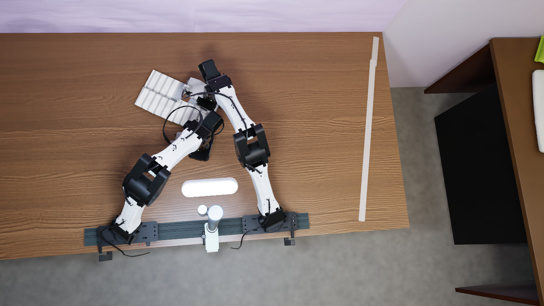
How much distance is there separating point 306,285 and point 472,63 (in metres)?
1.438

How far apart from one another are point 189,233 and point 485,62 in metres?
1.714

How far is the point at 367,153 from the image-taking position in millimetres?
1733

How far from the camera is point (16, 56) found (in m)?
1.616

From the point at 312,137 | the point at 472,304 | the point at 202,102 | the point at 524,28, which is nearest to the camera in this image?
the point at 202,102

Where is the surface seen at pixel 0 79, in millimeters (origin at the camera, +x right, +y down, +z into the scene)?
(-993, -268, 1589)

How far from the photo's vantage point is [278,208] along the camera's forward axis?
1.442 meters

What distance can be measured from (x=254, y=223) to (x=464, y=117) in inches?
53.80

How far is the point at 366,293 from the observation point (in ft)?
7.685

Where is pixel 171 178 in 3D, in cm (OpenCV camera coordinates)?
(-37.1, 9.3, 160.2)

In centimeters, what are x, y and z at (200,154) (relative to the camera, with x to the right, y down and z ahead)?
(-24.7, 0.7, 150.0)

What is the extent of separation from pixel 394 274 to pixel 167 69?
1622 mm

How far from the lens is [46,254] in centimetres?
148.7

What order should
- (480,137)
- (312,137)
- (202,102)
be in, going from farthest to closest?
(480,137) > (312,137) > (202,102)

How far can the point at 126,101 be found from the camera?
1638mm

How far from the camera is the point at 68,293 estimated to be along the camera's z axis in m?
2.134

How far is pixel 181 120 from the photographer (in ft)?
5.355

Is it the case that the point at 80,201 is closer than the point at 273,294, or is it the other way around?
the point at 80,201

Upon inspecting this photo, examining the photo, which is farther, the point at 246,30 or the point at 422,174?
the point at 422,174

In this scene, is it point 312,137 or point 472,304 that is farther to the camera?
point 472,304

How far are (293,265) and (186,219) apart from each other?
3.040 ft

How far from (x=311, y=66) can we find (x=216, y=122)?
0.562m

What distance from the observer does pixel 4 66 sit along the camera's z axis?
63.05 inches
